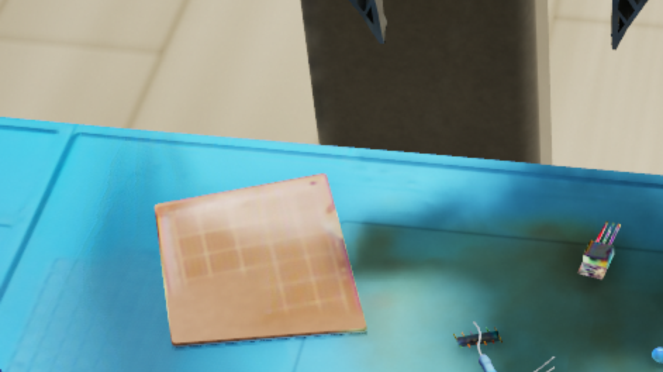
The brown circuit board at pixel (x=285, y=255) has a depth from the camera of 82 cm.
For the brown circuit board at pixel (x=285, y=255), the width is 7 cm.
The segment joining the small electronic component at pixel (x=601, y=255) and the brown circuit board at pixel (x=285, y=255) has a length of 12 cm.
